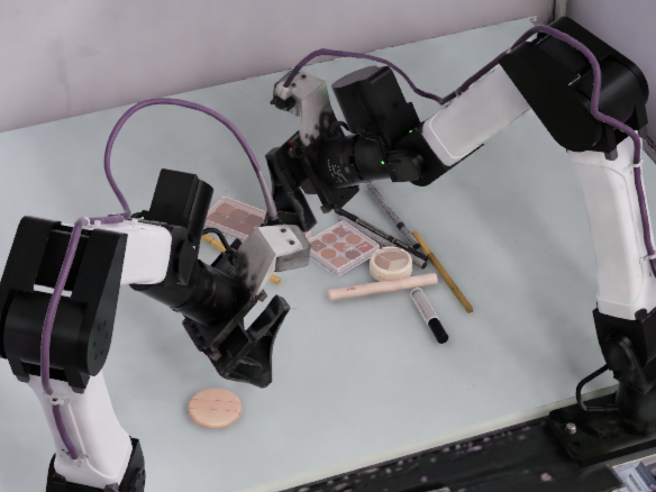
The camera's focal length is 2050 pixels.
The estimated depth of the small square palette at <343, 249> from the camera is 7.9 feet.
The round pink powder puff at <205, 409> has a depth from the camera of 7.2 feet.
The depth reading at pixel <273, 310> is 6.8 feet.
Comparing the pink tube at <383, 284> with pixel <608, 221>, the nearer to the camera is pixel <608, 221>.
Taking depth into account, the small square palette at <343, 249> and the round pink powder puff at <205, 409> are 1.0 feet apart.
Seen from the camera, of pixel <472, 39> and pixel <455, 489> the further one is pixel <472, 39>.
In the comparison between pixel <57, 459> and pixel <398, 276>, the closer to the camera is pixel <57, 459>.
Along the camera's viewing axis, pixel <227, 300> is 6.8 feet out.
